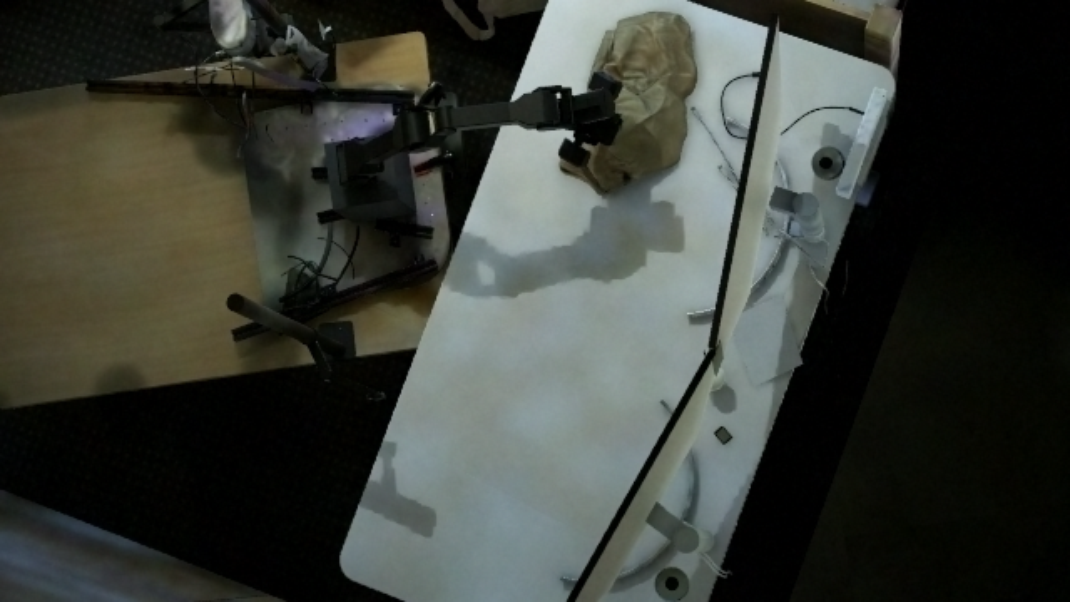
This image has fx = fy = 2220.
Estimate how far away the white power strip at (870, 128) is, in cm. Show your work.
True size ≈ 22.5 cm
Edge pixels: (846, 197), (885, 90)
Size in the image = √((885 - 846)² + (197 - 90)²) = 114 px
Distance from the camera = focal length · true size / size in the image = 2220 · 22.5 / 114 = 438.2 cm
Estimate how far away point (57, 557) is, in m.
4.753
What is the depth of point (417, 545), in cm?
449.5
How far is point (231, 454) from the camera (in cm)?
555.8
